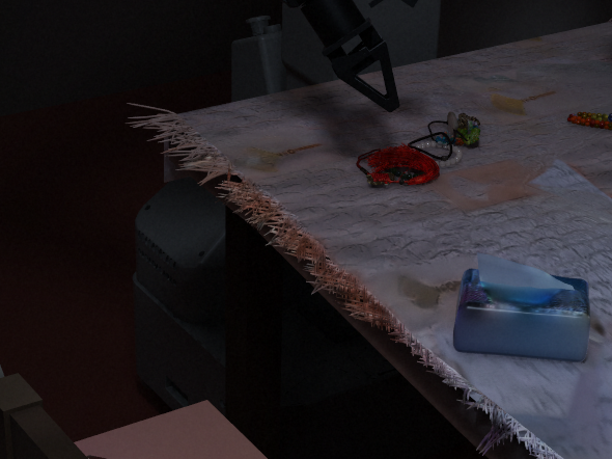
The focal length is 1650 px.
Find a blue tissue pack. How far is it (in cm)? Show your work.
Pixel: (544, 317)
Edges: (456, 301), (590, 312)
Span in pixels = sqrt((590 - 456)^2 + (312 - 301)^2) = 134 px
Actual span: about 13.5 cm
Depth = focal length * actual span / span in pixels = 1650 * 13.5 / 134 = 166.2 cm
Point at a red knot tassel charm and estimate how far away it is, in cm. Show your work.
Pixel: (402, 155)
Edges: (356, 166), (436, 163)
Span in pixels = sqrt((436 - 356)^2 + (166 - 163)^2) = 80 px
Actual span: about 9.8 cm
Depth = focal length * actual span / span in pixels = 1650 * 9.8 / 80 = 202.1 cm
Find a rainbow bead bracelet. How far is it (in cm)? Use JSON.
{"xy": [593, 120], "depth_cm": 218.1}
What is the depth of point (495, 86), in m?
2.276
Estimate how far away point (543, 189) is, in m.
2.018
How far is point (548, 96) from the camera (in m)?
2.261
